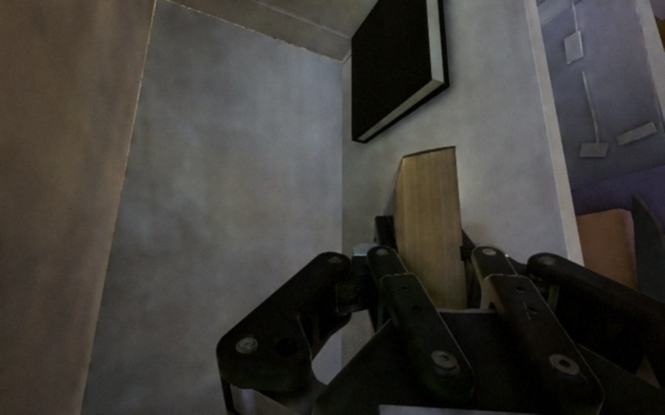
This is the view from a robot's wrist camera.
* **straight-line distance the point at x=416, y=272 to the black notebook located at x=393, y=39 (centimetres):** 31.2
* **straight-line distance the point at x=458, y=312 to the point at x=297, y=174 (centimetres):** 38.3
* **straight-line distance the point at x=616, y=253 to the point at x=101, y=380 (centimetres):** 48.4
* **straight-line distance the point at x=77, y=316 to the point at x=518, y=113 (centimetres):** 37.6
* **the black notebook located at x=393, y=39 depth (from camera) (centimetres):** 35.9
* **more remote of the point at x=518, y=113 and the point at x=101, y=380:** point at x=101, y=380
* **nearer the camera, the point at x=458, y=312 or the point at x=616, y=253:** point at x=458, y=312
